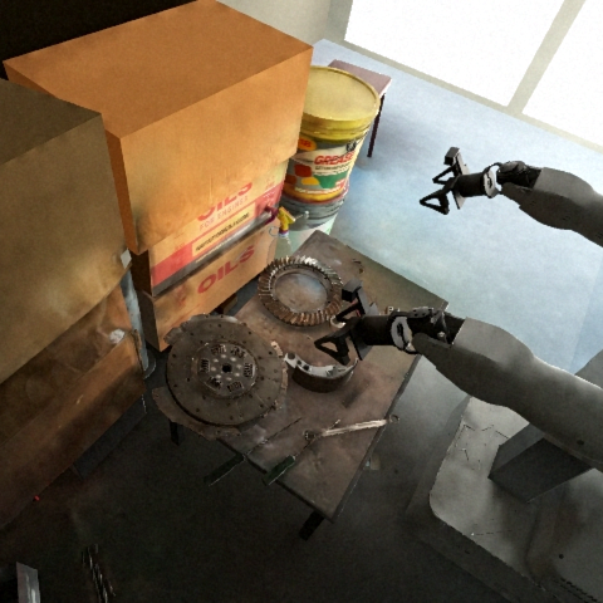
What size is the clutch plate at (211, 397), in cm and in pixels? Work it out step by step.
Physical size ≈ 30.1 cm
Edges: (172, 347), (276, 399)
Apparent size = √((276 - 172)² + (399 - 347)²) = 116 px
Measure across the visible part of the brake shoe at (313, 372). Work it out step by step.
Physical size ≈ 16.1 cm
Edges: (291, 370), (350, 377)
Apparent size = √((350 - 291)² + (377 - 370)²) = 59 px
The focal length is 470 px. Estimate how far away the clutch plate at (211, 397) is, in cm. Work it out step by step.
Depth = focal length × physical size / apparent size = 470 × 30.1 / 116 = 122.0 cm
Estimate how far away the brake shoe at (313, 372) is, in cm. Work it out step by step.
Depth = focal length × physical size / apparent size = 470 × 16.1 / 59 = 128.3 cm
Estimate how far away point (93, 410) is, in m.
1.149
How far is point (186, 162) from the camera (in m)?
1.147
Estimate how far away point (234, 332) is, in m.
1.307
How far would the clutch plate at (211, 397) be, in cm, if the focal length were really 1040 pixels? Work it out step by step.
Depth = focal length × physical size / apparent size = 1040 × 30.1 / 116 = 269.9 cm
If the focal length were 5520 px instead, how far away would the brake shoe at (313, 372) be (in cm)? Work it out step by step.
Depth = focal length × physical size / apparent size = 5520 × 16.1 / 59 = 1506.3 cm
